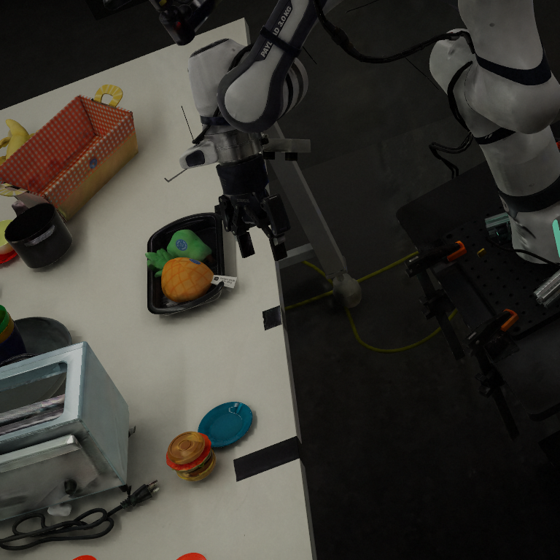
Which one's further back, the black pot at (36, 243) or the light blue toaster oven at (47, 464)? Answer: the black pot
What's the camera depth reading for the plush pineapple at (192, 286), in cm? Answer: 320 centimeters
How far would I have to move to get from the power cord at (48, 531) to the light blue toaster oven at (47, 464) in a straight line, in cm? Answer: 12 centimeters
Which is further off, pixel (115, 148) or the small teal plate at (217, 424)? Answer: pixel (115, 148)
Pixel (205, 128) vs pixel (76, 247): is the first one farther from the camera? Return a boolean. Answer: false
Pixel (525, 539) or the power cord at (48, 531): which one is nearer the camera? Answer: the power cord at (48, 531)
